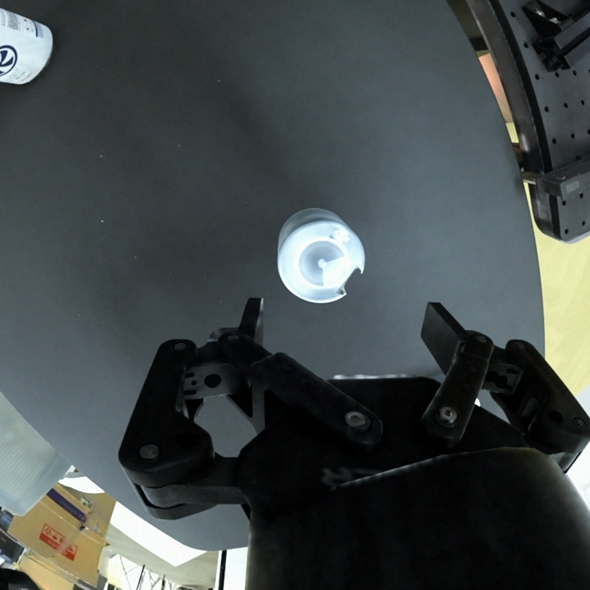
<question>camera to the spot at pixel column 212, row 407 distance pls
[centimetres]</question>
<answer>32.5 centimetres</answer>
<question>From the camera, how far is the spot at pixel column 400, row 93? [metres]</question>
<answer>0.211 metres</answer>
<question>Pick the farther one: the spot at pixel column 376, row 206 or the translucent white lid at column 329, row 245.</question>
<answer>the spot at pixel column 376, row 206</answer>
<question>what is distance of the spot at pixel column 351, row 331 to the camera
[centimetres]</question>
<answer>29.2 centimetres</answer>
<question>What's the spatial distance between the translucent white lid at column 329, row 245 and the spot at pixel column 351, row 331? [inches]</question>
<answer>4.3 inches</answer>
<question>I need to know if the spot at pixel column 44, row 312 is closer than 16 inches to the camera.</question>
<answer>yes</answer>
